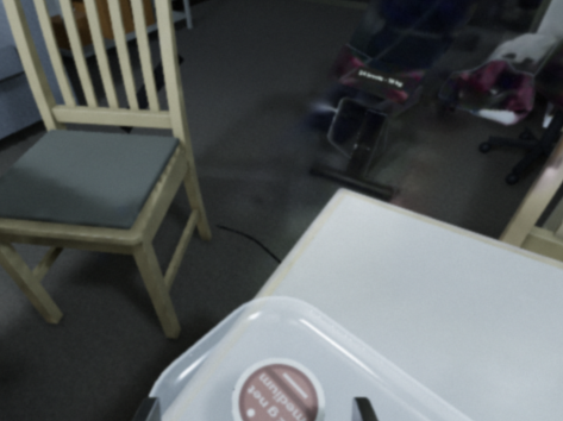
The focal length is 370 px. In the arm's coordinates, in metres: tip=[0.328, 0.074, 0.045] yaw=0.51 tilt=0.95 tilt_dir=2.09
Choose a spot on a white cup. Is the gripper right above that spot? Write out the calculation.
White cup: pixel (294, 416)
Spot straight below the gripper: (258, 413)
Offset right in the image ≈ 0.019 m
Offset up in the image ≈ -0.001 m
Image right, in the arm's axes = (cos(yaw), sin(yaw)) = (cos(0.51), sin(0.51)) = (0.873, 0.488)
Image up, in the arm's axes = (-sin(yaw), cos(yaw)) = (-0.488, 0.873)
Move = offset right * image right + offset up * image up = 0.019 * (0.873, 0.488) + (-0.001) * (-0.488, 0.873) = (0.017, 0.008) m
New position = tip + move = (0.328, 0.074) + (0.017, 0.008) = (0.345, 0.082) m
Length of the move = sqrt(0.017^2 + 0.008^2) = 0.019 m
Lined up (within 0.02 m)? 0.019 < 0.02, so yes
